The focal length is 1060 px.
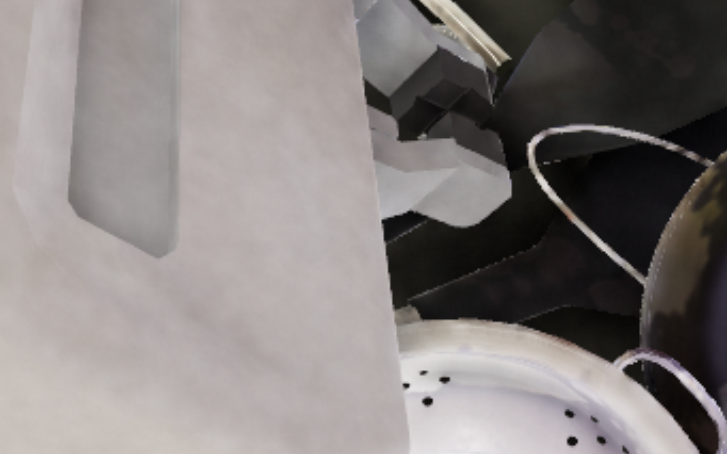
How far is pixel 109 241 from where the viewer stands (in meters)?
0.14

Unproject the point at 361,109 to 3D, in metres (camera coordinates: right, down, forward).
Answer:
(0.000, -0.021, 0.189)

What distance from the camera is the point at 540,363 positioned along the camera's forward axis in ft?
0.63

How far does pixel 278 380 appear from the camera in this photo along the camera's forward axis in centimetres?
14.0

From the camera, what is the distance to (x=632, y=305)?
239mm

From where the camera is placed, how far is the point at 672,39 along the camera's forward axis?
0.25 m

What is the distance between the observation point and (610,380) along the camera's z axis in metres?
0.19

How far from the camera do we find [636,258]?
245mm

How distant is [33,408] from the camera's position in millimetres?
124

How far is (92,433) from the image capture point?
0.13m

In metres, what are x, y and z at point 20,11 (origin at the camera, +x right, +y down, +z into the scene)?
(-0.042, -0.027, 0.137)
